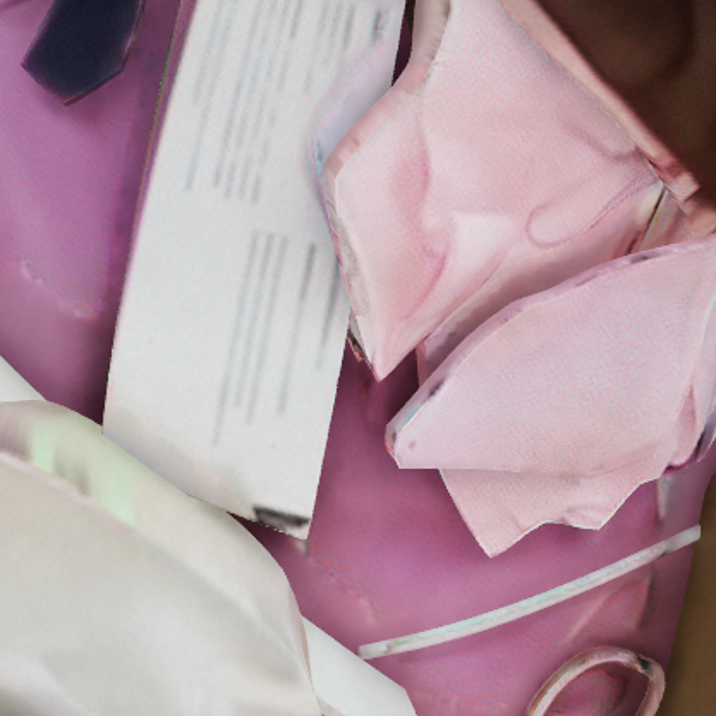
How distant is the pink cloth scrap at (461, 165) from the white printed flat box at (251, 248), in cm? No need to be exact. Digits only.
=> 4
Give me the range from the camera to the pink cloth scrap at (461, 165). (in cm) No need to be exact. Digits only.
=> 11
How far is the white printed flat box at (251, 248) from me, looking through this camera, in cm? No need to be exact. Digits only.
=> 13
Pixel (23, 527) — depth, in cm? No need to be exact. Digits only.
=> 10
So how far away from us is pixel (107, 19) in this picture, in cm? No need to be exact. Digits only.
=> 14
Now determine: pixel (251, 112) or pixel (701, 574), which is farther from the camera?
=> pixel (701, 574)
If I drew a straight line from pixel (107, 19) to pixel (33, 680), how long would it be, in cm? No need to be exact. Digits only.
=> 14
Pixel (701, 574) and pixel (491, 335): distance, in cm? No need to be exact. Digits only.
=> 9
